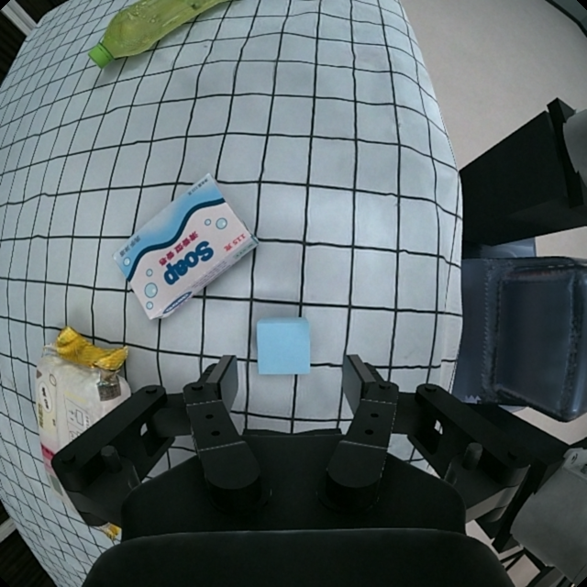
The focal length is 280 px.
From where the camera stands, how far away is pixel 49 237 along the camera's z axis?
215mm

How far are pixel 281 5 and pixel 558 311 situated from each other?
511 millimetres

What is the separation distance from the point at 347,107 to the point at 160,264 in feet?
0.687

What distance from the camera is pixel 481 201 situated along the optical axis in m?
0.421

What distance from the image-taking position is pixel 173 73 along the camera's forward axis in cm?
21.5

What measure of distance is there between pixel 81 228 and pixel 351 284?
0.260m

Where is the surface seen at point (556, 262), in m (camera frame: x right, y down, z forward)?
(0.408, -0.048, 0.299)

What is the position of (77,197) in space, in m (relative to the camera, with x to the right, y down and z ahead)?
(-0.220, -0.097, 0.215)

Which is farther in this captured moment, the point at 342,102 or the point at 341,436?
the point at 342,102

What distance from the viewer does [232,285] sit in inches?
8.57

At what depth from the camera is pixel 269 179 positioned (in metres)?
0.213

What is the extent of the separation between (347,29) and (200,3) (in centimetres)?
17.4

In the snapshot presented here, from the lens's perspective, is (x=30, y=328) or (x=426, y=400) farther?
(x=30, y=328)

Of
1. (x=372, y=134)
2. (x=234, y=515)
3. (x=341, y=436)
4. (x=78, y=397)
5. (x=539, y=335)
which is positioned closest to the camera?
(x=234, y=515)

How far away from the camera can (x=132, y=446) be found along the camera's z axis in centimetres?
7.3

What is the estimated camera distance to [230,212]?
18.3 centimetres

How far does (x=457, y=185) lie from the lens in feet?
0.754
